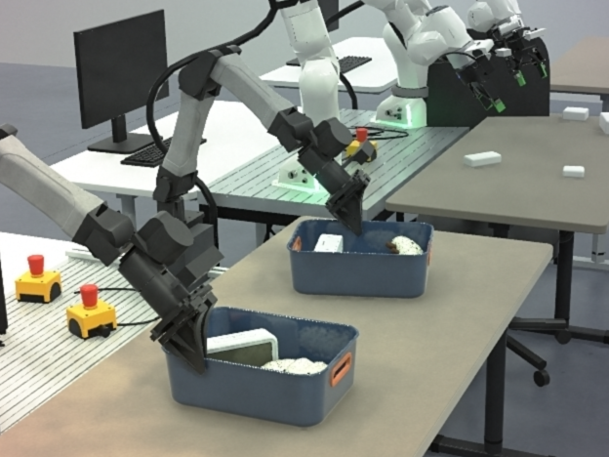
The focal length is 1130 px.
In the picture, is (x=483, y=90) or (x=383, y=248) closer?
(x=383, y=248)

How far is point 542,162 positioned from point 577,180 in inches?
8.03

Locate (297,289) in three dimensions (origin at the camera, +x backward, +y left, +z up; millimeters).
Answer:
(-2230, 14, -120)

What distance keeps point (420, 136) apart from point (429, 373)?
212.2cm

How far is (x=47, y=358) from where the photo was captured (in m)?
2.277

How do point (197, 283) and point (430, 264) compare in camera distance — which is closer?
point (430, 264)

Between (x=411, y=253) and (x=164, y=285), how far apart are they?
0.666 metres

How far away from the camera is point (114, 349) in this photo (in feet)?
7.616

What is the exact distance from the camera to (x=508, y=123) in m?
3.927

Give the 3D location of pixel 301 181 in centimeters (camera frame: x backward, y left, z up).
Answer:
(-334.9, 1.0, 14.0)

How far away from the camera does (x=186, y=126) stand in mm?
2479

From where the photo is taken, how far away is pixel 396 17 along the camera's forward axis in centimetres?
329.2

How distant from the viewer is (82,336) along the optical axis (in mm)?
2357

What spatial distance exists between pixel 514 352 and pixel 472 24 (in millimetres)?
1114

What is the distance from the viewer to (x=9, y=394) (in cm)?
214.0

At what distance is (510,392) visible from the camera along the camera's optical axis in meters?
3.776

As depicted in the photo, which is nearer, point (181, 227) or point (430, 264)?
point (181, 227)
